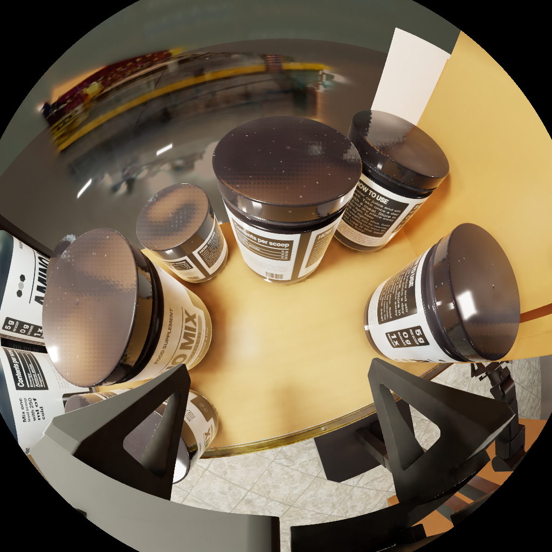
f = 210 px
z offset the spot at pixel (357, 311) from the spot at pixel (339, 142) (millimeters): 132
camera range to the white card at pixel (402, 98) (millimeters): 206
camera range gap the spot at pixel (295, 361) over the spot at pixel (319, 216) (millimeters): 118
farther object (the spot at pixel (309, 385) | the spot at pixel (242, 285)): spot at pixel (242, 285)
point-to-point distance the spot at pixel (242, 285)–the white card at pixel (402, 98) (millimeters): 392
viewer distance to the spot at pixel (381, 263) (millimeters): 312
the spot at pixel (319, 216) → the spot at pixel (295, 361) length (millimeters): 196
